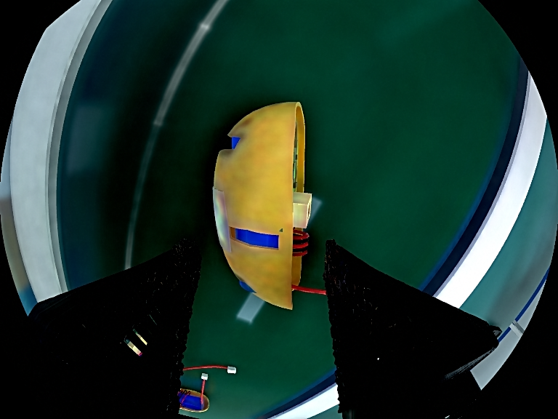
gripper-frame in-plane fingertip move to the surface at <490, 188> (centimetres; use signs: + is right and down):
(+15.6, -3.2)
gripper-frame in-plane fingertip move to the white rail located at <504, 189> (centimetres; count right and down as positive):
(+16.2, -3.6)
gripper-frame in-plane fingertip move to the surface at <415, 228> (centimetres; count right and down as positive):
(+8.9, -0.5)
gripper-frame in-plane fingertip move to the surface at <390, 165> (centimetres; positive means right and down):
(+6.5, -3.9)
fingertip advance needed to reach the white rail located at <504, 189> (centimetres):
0.5
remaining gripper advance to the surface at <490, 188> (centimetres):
1.4
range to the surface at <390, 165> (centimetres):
9.5
